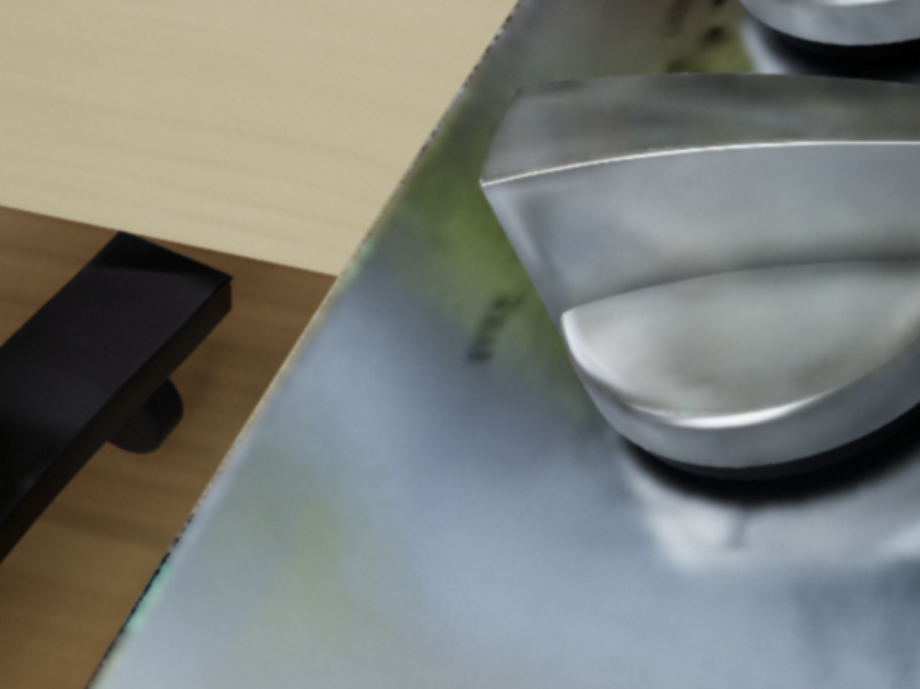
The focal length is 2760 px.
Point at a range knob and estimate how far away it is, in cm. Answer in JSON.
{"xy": [647, 202], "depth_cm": 30.1}
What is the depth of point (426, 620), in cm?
31.0
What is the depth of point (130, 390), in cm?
135.3
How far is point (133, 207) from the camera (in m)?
0.580
